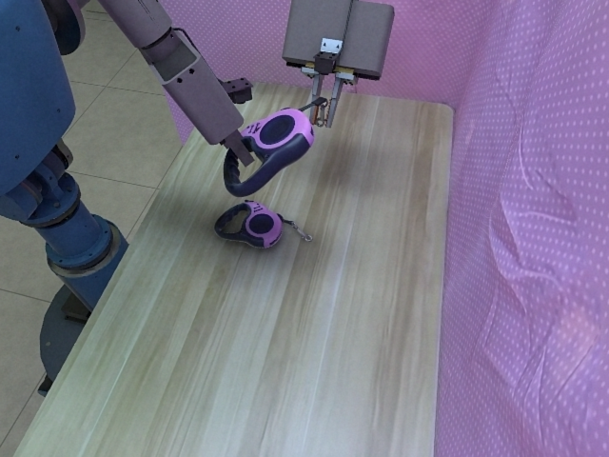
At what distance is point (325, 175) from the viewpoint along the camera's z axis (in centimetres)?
94.9

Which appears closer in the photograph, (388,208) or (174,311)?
(174,311)

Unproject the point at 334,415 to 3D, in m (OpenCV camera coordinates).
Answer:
(0.045, 0.283, 0.665)

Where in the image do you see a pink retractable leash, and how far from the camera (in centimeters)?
[276,141], 51.7 centimeters

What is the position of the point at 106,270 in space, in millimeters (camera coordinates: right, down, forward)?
(-433, 92, 960)

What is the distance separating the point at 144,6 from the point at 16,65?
0.317 metres

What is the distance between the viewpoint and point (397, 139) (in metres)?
1.007

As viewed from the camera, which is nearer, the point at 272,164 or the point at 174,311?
the point at 272,164

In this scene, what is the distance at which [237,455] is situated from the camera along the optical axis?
2.092ft

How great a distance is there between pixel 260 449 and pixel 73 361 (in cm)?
34.5

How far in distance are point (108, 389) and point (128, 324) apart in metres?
0.111

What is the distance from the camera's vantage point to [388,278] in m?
0.798

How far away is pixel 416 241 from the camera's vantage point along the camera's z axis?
2.766 ft

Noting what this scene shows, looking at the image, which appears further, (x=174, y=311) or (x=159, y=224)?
(x=159, y=224)

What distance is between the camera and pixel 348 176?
945mm

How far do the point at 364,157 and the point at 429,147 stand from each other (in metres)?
0.150

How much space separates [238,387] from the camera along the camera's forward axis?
69.4cm

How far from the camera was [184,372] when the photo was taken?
2.331ft
